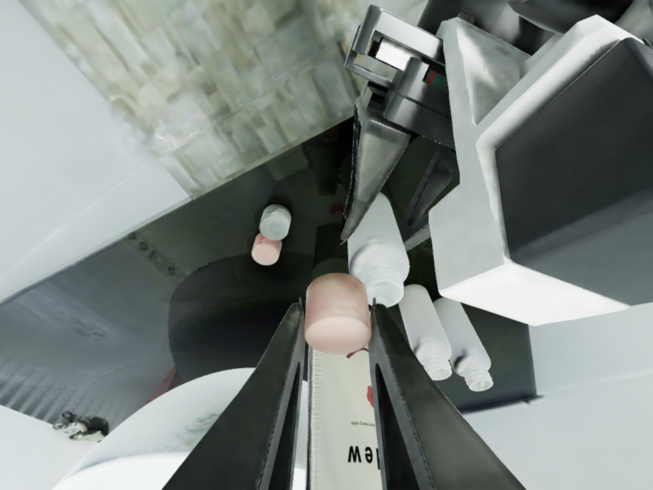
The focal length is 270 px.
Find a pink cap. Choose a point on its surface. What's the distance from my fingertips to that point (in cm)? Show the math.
Where the fingertips would meet: at (336, 313), depth: about 10.3 cm
Pink cap: at (332, 321), depth: about 8.8 cm
Ahead = object depth - fingertip depth = 8.8 - 10.3 = -1.5 cm
Right of the fingertips: about -0.2 cm
Down from the fingertips: about -0.1 cm
Straight-line distance = sqrt(ahead^2 + right^2 + down^2) = sqrt((-1.5)^2 + (-0.2)^2 + (-0.1)^2) = 1.5 cm
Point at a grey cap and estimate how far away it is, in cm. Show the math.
Pixel: (271, 226)
Edge pixels: (270, 239), (279, 204)
Size in pixels = sqrt((279 - 270)^2 + (239 - 204)^2) = 36 px
Physical size: about 3.0 cm
Distance = focal length * physical size / size in pixels = 270 * 3.0 / 36 = 22.5 cm
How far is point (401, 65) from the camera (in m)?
0.096
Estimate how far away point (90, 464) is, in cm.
22.9
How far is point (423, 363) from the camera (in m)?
0.232
